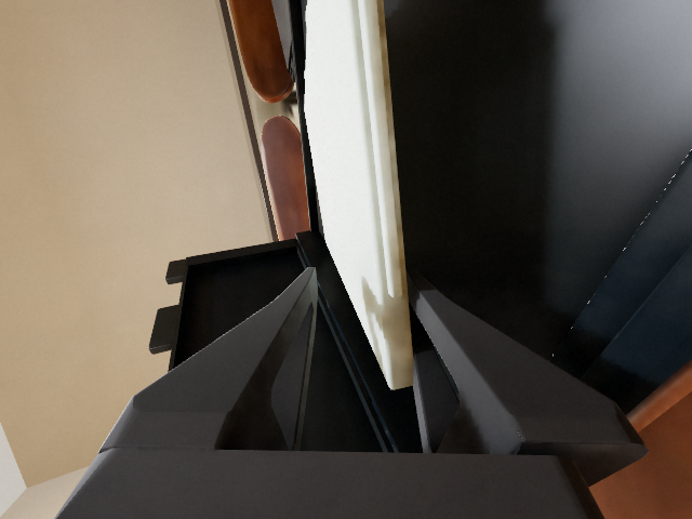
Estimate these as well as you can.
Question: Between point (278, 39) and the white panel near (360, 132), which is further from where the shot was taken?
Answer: point (278, 39)

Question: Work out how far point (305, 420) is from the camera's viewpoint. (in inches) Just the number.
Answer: 8.8

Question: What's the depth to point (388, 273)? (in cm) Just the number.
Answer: 8.6

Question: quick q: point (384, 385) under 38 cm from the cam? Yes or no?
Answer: yes

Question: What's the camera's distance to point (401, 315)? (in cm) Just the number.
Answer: 9.3

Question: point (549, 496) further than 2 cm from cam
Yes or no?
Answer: yes

